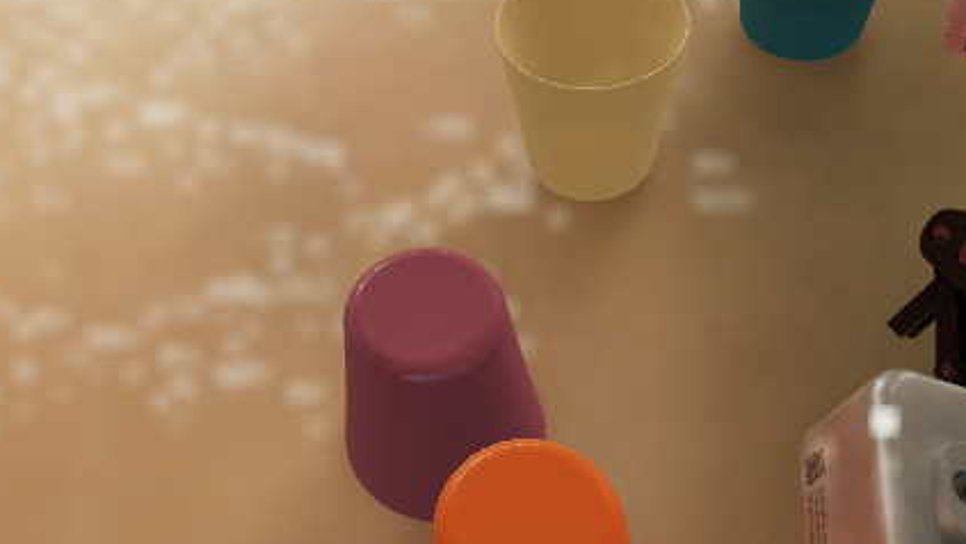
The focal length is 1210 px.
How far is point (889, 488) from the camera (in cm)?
17.2
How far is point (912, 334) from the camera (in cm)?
38.8
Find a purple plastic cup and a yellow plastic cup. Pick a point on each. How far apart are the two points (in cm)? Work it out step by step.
Purple plastic cup: pixel (478, 389), depth ≈ 41.3 cm
Yellow plastic cup: pixel (581, 106), depth ≈ 48.6 cm
Gap across the image ≈ 11.2 cm
Depth gap = 48.6 − 41.3 = 7.3 cm
Distance = √(gap across the image² + depth gap²) = √(11.2² + 7.3²) = 13.4 cm
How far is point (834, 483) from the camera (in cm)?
18.6
